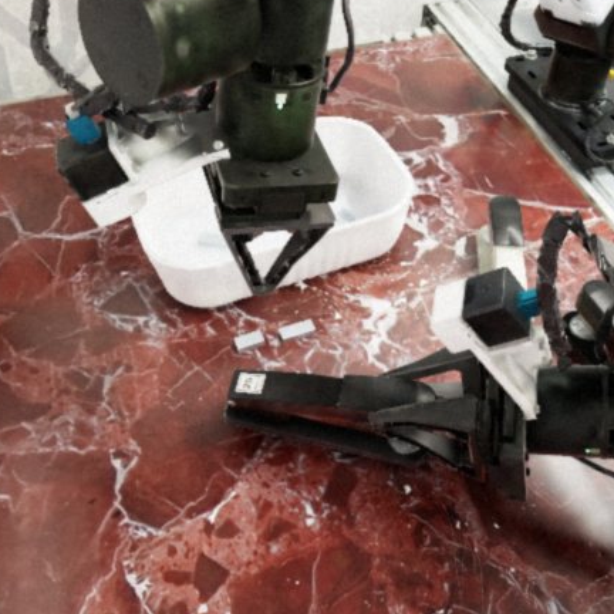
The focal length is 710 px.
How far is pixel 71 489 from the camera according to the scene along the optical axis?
51.8 centimetres

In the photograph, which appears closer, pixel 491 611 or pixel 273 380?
pixel 491 611

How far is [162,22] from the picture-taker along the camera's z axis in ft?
0.933

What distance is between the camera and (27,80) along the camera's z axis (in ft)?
3.075

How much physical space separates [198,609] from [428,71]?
26.96 inches

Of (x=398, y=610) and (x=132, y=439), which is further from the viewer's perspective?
(x=132, y=439)

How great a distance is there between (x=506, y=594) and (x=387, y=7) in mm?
809

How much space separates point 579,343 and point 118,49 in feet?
1.411

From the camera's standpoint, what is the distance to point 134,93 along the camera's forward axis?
0.312 meters

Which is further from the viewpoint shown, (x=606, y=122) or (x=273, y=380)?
(x=606, y=122)

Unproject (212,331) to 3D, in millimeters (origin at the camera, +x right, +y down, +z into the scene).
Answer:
(-81, 21, 612)

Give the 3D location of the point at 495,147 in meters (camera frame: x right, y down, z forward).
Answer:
(0.207, -0.175, 0.775)

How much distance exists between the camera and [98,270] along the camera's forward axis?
66.8 cm

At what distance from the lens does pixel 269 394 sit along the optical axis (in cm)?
49.6

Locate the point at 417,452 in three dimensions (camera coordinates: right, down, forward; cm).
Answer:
(8.0, 10.5, 51.6)

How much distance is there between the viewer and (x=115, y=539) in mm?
491

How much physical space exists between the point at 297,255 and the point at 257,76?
0.114m

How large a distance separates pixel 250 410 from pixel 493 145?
438mm

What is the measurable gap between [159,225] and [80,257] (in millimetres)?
81

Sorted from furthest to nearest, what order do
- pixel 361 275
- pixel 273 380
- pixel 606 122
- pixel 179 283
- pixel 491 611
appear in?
pixel 606 122 → pixel 361 275 → pixel 179 283 → pixel 273 380 → pixel 491 611

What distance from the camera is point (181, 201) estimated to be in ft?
2.317

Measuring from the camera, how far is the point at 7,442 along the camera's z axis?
546mm

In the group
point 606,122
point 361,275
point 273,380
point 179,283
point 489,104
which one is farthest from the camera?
point 489,104
